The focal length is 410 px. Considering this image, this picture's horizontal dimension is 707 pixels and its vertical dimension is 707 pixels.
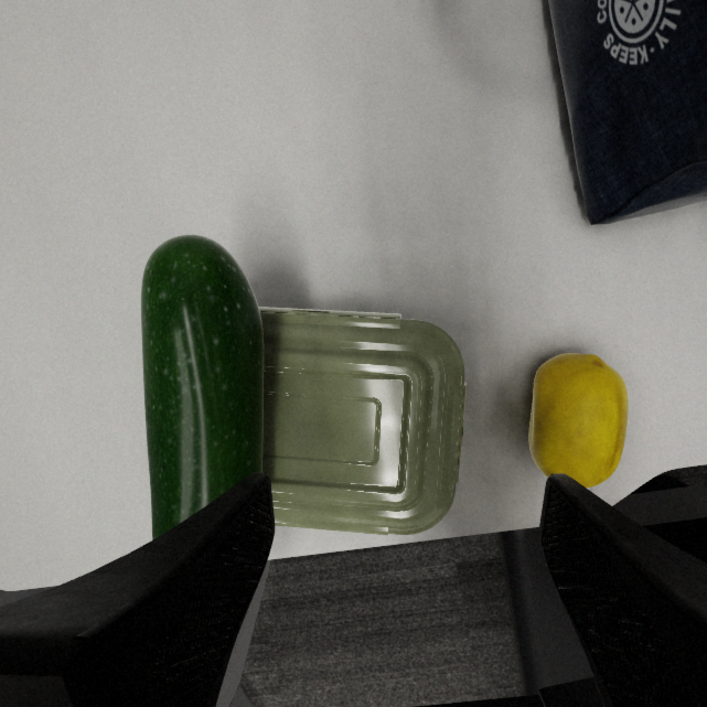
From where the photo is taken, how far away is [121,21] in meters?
0.25

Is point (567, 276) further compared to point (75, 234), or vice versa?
point (75, 234)

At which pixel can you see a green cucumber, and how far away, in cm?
(226, 397), 15.1 cm

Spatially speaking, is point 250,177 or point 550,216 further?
point 250,177

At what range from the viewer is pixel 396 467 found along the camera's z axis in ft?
0.60

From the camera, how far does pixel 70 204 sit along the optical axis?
0.850ft

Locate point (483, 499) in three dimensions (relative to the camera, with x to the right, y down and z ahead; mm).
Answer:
(79, 88, 238)

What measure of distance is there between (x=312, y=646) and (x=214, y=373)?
1.14 m

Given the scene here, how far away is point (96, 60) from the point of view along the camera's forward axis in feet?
0.82

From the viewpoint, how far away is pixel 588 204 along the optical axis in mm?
208

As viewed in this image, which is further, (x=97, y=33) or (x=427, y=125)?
(x=97, y=33)

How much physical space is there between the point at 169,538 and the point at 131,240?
8.71 inches

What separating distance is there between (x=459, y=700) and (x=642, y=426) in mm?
1123

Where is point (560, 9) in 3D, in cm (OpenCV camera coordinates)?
(9.5, -15.5, 19.2)

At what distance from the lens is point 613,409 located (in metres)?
0.18

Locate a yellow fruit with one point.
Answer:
(569,409)

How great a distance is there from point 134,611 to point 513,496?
0.22 m

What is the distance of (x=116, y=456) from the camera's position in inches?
10.49

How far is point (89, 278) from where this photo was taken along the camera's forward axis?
26.1cm
